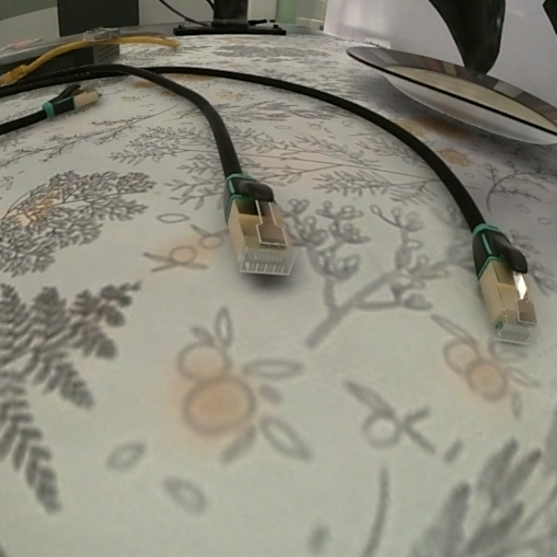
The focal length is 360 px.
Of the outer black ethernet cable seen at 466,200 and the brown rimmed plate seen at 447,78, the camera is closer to the outer black ethernet cable.
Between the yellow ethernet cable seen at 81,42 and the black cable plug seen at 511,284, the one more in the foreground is the black cable plug.
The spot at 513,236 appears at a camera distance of eleven centimetres.
